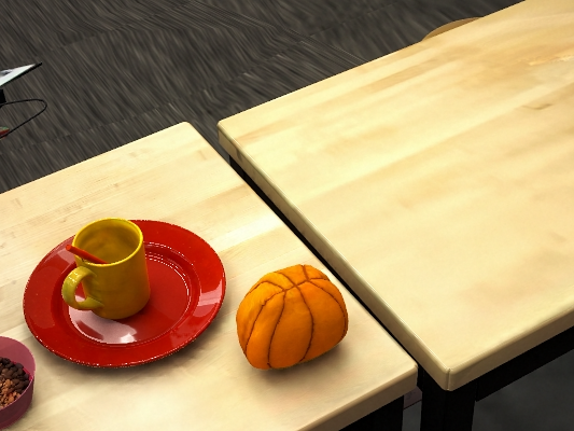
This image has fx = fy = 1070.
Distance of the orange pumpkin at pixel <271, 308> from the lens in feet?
The orange pumpkin at pixel <271, 308> sits about 4.0 ft away.

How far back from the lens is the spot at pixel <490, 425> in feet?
Its depth is about 7.8 ft.

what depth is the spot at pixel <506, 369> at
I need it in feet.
Its depth is about 4.5 ft.

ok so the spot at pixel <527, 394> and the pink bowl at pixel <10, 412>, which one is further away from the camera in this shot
It's the spot at pixel <527, 394>.

